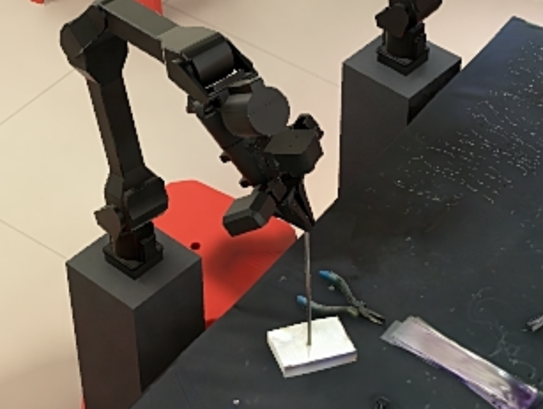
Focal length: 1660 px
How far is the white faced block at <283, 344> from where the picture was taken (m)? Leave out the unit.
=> 2.20
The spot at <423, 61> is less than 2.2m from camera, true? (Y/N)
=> N
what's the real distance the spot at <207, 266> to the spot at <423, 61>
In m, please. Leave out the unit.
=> 0.50
